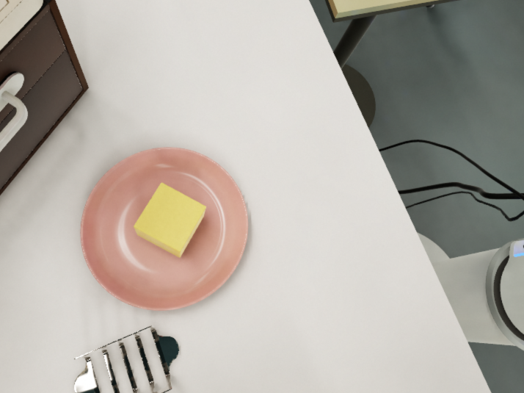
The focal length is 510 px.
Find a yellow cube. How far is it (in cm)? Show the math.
Pixel: (173, 214)
Opposite edges: (155, 244), (183, 194)
Size in the image = sqrt((183 - 155)^2 + (244 - 194)^2) = 57 px
Real size ≈ 7.1 cm
Distance = focal length * real size / size in the image = 510 * 7.1 / 57 = 63.5 cm
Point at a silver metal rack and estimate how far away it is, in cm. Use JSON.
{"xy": [169, 349], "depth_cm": 59.0}
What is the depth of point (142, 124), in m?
0.677
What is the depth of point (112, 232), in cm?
61.9
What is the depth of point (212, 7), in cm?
76.0
